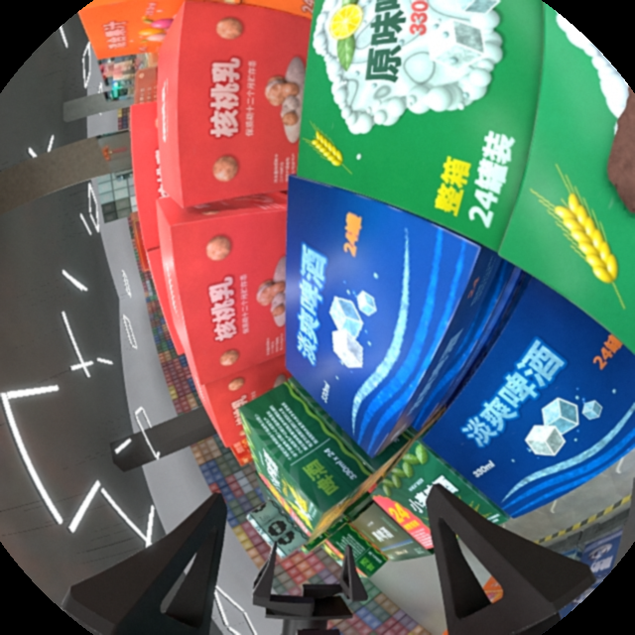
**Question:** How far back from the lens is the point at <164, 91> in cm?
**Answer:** 29.7

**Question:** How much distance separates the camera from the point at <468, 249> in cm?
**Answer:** 19.1

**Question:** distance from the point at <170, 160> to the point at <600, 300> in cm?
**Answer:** 56.2

